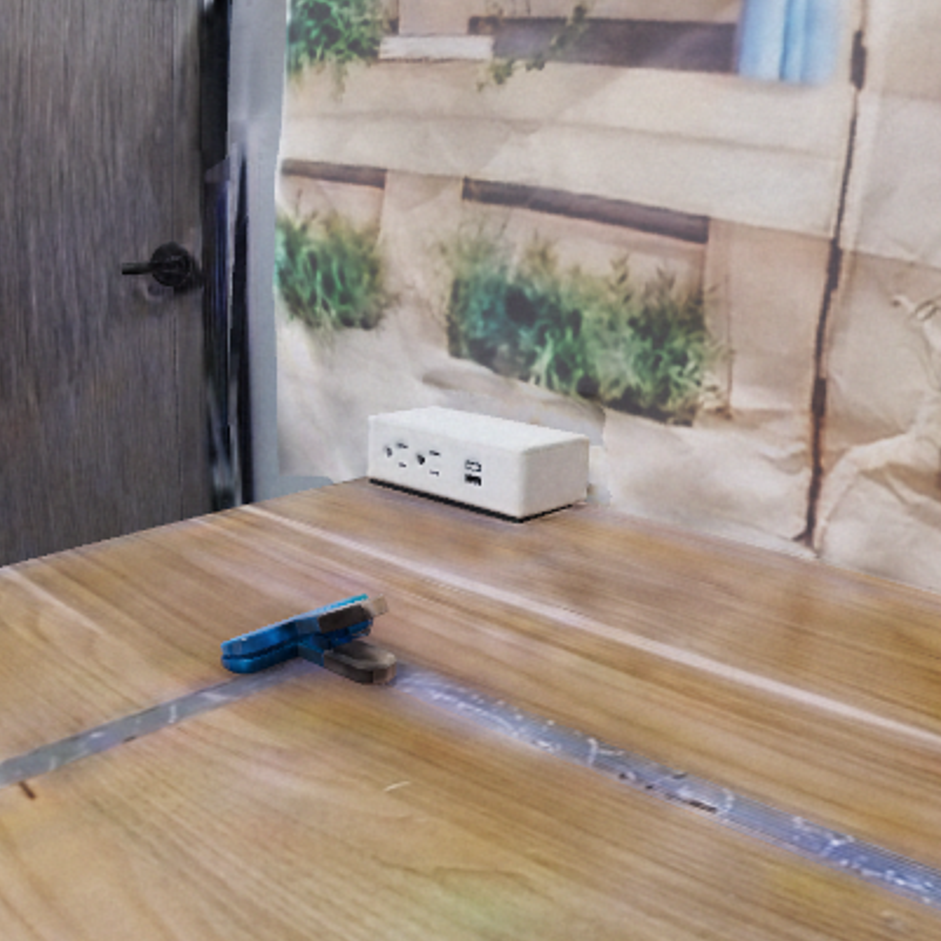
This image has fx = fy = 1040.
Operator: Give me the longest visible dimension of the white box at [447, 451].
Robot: Roughly 15.2 centimeters.
